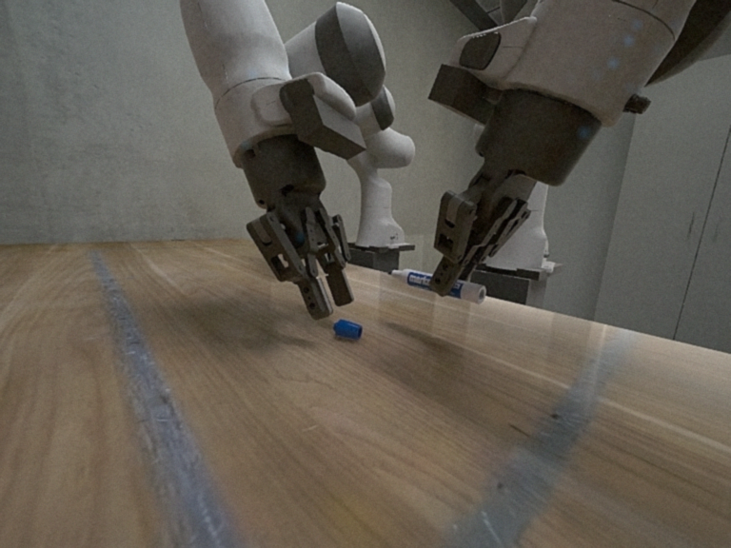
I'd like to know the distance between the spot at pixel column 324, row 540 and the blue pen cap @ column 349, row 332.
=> 0.186 m
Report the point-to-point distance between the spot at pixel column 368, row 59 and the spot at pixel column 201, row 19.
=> 0.160 m
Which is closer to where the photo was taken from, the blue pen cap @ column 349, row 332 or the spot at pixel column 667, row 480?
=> The spot at pixel column 667, row 480
